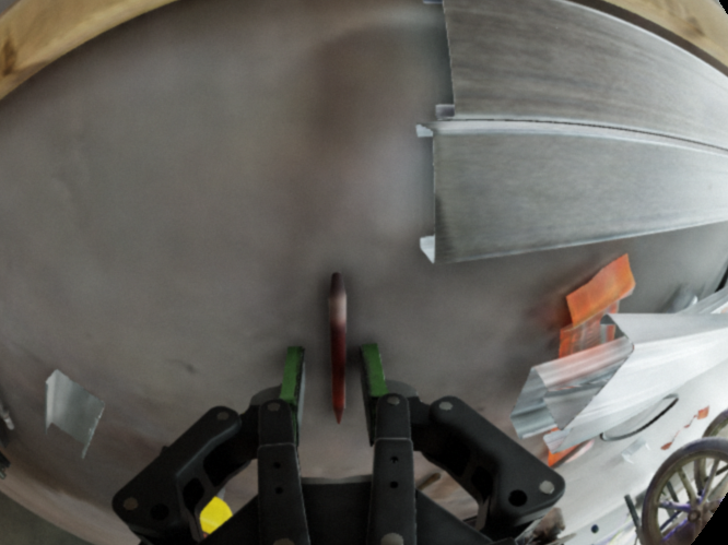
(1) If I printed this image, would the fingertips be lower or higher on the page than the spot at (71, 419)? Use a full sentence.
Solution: In the image, the fingertips appear higher than the spot at (71, 419).
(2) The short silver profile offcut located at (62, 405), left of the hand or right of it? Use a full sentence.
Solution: Relative to my fingers, the short silver profile offcut located at (62, 405) is on my left.
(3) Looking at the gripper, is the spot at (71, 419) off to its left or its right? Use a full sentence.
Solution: With respect to the fingers, the spot at (71, 419) is located on the left.
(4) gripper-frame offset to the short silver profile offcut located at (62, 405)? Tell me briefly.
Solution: You'd move 0.231 m left, 0.084 m down and 0.013 m forward.
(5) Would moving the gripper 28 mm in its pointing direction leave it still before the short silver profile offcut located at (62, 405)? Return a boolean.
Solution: false
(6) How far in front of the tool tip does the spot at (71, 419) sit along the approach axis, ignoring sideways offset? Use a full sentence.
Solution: The approach-axis offset between the TCP and the spot at (71, 419) is 0.017 m.
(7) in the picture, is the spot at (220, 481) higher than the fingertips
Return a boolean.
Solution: False.
